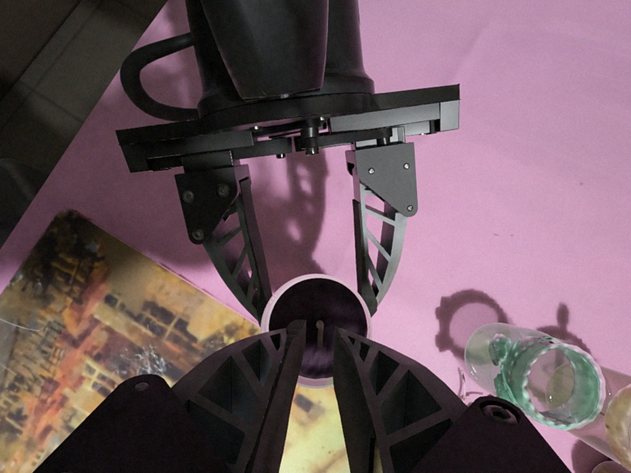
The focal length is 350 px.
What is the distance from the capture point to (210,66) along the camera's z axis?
130 mm

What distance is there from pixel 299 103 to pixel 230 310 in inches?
7.88

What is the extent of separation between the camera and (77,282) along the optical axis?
284mm

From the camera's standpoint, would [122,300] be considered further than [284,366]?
Yes

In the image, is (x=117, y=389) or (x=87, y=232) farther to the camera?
(x=87, y=232)

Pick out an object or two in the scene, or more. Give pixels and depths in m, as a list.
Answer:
- green trimmed glass jar [529,377]: 0.265 m

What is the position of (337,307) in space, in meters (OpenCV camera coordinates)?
(0.009, 0.029, 0.142)

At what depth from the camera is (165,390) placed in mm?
58

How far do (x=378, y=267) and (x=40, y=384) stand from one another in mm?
284

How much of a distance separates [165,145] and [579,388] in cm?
26.9

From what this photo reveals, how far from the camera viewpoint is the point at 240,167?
15.8 centimetres

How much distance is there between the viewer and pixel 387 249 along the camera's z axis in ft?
0.56

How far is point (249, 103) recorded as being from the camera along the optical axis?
0.12 meters

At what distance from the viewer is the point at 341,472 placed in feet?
0.85

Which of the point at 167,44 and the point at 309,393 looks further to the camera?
the point at 309,393

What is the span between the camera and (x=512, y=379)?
20.4 cm

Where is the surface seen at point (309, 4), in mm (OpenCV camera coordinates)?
(-1, -53, 79)

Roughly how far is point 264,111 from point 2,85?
4.582ft
